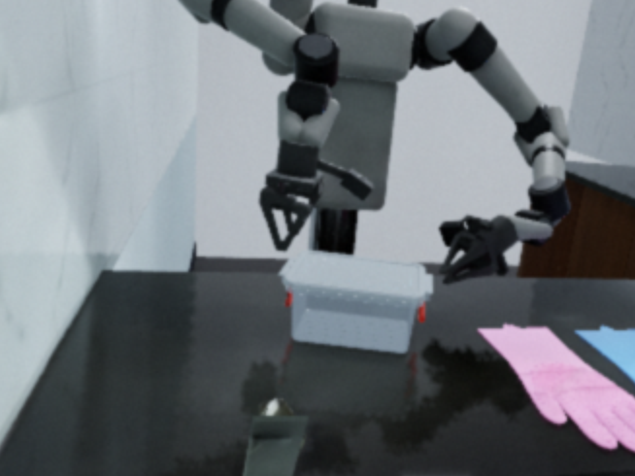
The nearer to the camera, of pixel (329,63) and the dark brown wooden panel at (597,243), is pixel (329,63).
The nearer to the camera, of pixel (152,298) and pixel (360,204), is pixel (152,298).
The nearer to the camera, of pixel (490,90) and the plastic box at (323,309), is the plastic box at (323,309).
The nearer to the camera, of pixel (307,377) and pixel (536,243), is pixel (307,377).
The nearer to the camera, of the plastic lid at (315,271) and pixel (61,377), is pixel (61,377).
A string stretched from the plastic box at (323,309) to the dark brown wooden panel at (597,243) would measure one thousand nine hundred eighty-two millimetres.
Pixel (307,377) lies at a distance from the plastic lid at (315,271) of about one hundred sixty-eight millimetres.
